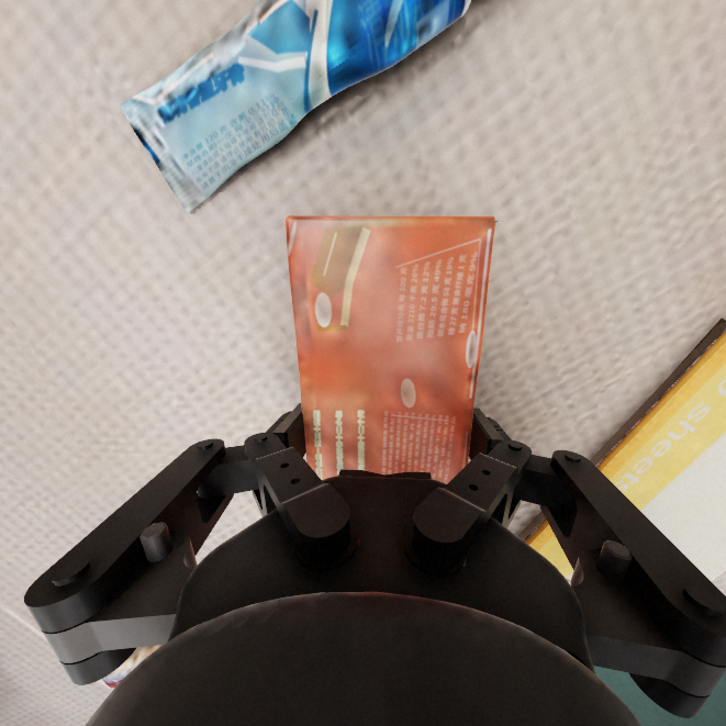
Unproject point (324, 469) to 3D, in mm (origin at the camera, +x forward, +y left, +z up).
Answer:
(136, 19, -59)

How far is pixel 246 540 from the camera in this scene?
6.1 centimetres

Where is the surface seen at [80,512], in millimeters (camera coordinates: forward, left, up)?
(234, 234, -130)

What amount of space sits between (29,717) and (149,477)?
1.422 ft

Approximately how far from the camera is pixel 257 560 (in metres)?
0.06

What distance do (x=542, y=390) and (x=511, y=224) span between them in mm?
107

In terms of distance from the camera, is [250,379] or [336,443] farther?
[250,379]

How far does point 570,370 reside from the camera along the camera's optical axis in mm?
159

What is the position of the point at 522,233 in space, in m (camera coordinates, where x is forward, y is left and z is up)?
(0.148, -0.094, 0.073)

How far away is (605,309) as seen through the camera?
149 mm

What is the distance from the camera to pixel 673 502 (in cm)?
15.4

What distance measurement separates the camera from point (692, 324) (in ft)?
0.47

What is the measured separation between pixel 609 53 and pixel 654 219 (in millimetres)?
83

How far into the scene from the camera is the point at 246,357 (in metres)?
0.18

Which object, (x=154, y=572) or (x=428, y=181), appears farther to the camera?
(x=428, y=181)

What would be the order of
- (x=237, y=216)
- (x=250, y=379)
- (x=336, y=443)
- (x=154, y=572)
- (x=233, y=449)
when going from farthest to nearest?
(x=250, y=379) → (x=237, y=216) → (x=336, y=443) → (x=233, y=449) → (x=154, y=572)

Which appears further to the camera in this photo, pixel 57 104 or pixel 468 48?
pixel 57 104

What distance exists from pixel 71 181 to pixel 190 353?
0.11 meters

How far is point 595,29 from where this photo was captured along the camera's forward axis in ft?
0.42

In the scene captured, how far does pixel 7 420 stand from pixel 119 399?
0.304 ft

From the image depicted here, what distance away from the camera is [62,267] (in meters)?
0.19

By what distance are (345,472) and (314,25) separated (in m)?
0.18

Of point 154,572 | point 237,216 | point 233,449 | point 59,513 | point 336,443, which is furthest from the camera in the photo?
point 59,513
